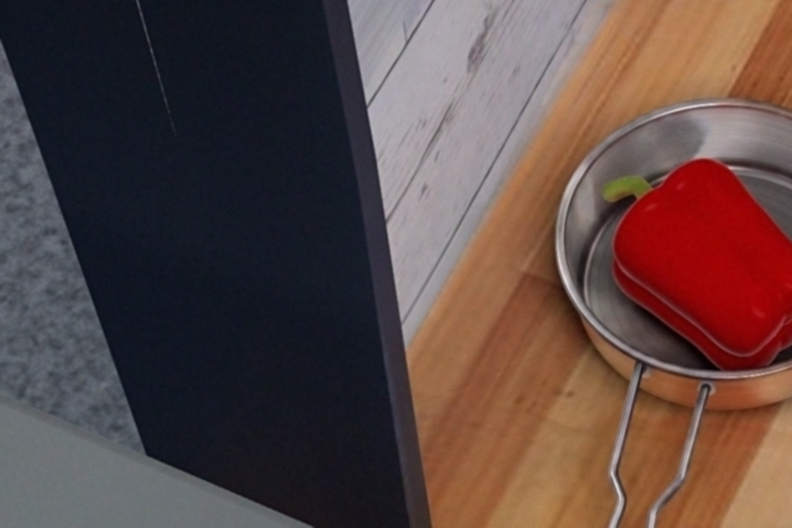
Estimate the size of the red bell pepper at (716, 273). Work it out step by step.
Physical size: about 6.9 cm
Endpoints: (629, 176), (783, 349)
Apparent size = sqrt((783 - 629)^2 + (349 - 176)^2) = 232 px
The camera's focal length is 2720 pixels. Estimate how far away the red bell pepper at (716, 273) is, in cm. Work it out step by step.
Depth = focal length * physical size / apparent size = 2720 * 6.9 / 232 = 80.9 cm
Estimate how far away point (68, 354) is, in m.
1.525
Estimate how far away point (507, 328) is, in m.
0.814
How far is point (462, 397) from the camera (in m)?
0.801
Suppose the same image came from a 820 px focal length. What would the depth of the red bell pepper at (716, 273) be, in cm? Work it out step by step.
Depth = focal length * physical size / apparent size = 820 * 6.9 / 232 = 24.4 cm
